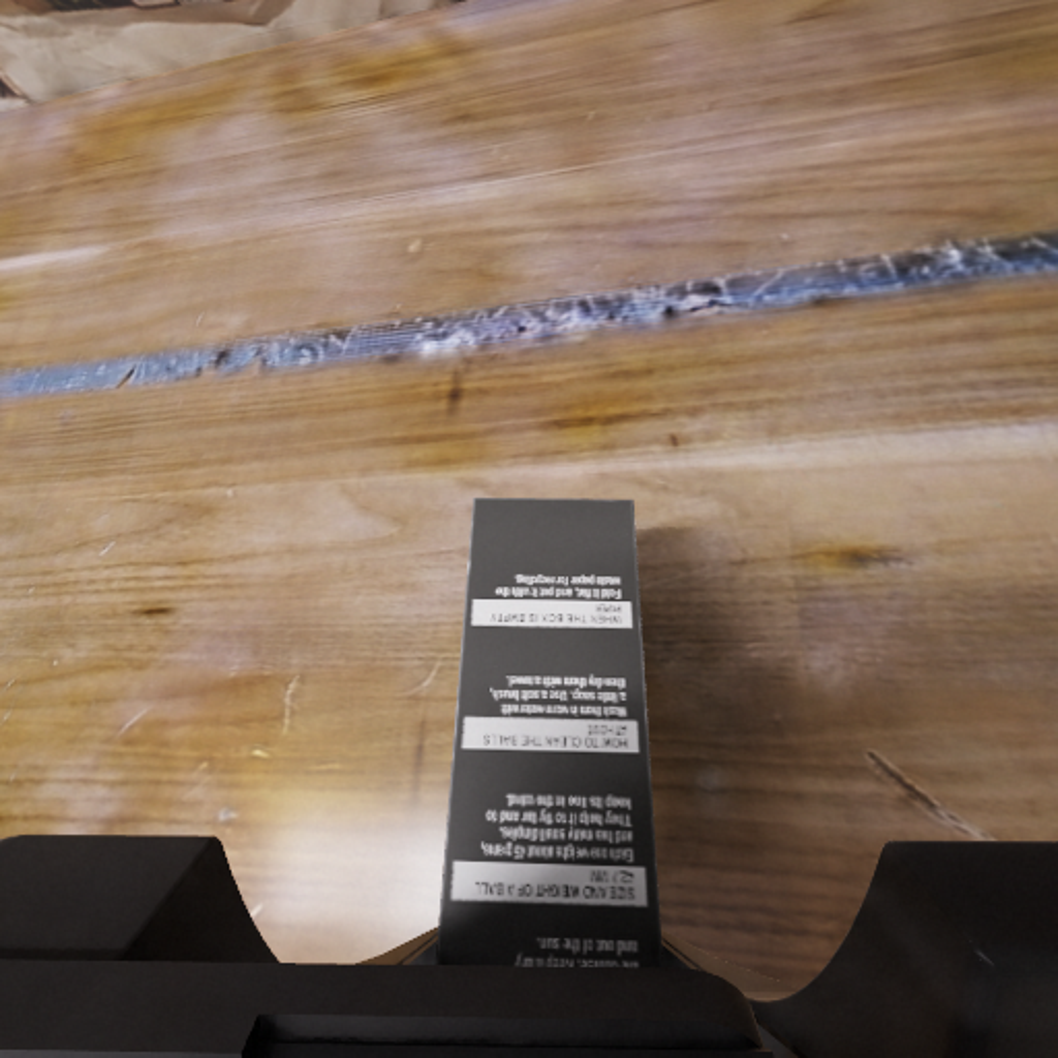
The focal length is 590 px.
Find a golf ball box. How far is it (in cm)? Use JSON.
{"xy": [563, 587], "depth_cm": 14.7}
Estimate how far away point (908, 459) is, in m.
0.217
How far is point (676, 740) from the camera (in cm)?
20.0
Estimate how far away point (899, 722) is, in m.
0.188
